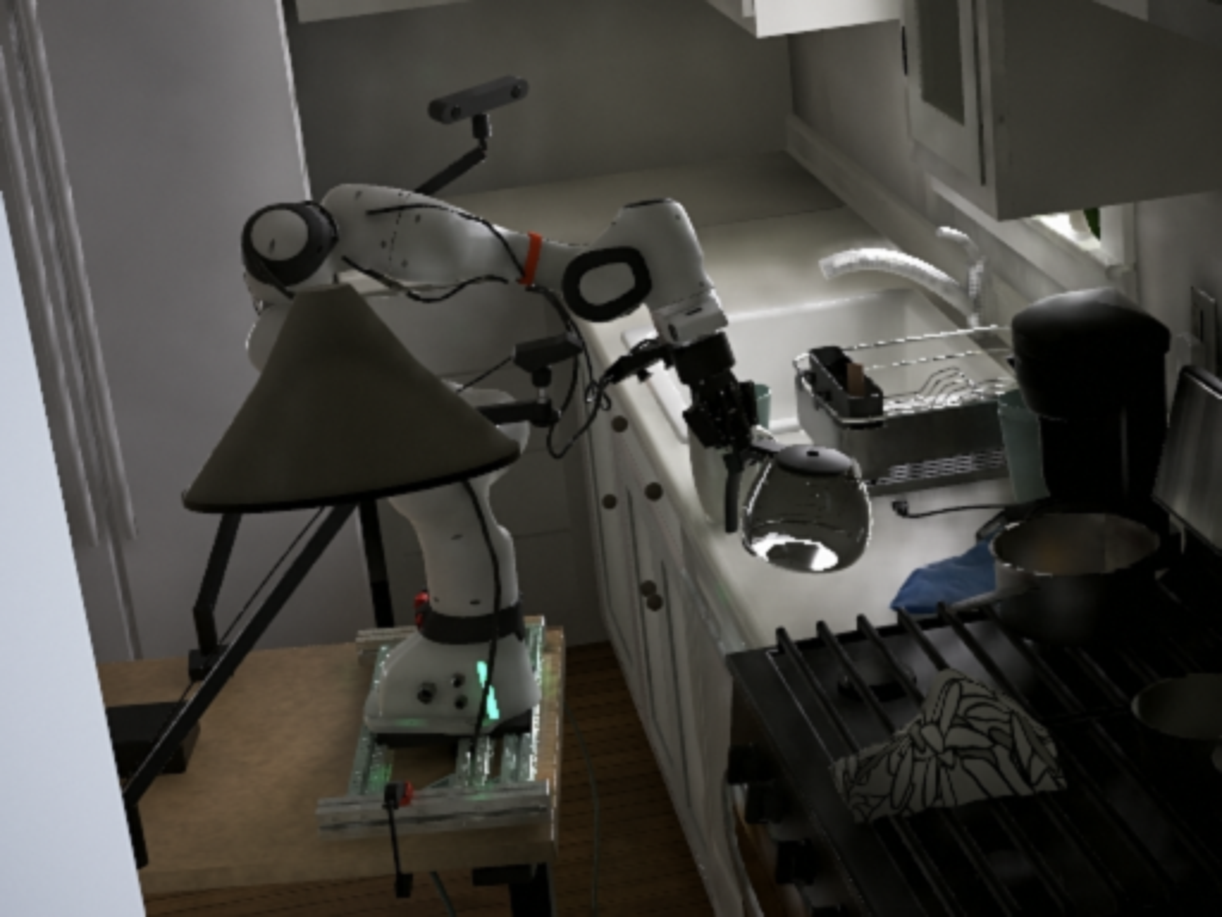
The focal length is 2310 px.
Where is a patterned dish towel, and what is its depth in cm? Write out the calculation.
Location: (970, 734)
Endpoints: (931, 683), (952, 806)
Size in the image = √((952 - 931)² + (806 - 683)²) = 125 px
Actual size ≈ 12.3 cm
Distance from the camera = focal length · actual size / size in the image = 2310 · 12.3 / 125 = 227.3 cm
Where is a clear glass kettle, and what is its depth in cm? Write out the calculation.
Location: (803, 485)
Endpoints: (742, 506), (871, 506)
Size in the image = 871 - 742 = 129 px
Actual size ≈ 15.7 cm
Distance from the camera = focal length · actual size / size in the image = 2310 · 15.7 / 129 = 281.1 cm
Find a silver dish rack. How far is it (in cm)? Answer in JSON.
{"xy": [917, 428], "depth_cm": 317.3}
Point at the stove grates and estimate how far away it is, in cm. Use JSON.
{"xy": [1115, 891], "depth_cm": 210.7}
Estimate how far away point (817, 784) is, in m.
2.431
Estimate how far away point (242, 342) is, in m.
4.499
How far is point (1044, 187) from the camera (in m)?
2.711
